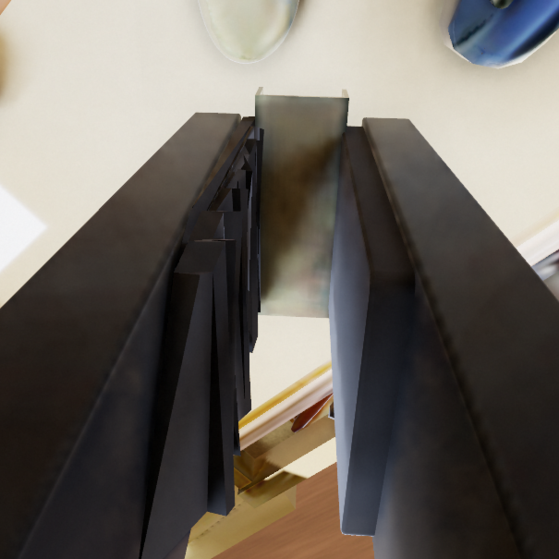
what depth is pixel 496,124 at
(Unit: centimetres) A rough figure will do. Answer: 12 centimeters.
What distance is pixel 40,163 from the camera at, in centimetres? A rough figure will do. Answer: 13 centimeters.
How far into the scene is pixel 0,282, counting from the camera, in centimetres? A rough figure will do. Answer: 14 centimeters.
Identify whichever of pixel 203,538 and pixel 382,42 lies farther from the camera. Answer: Pixel 203,538.
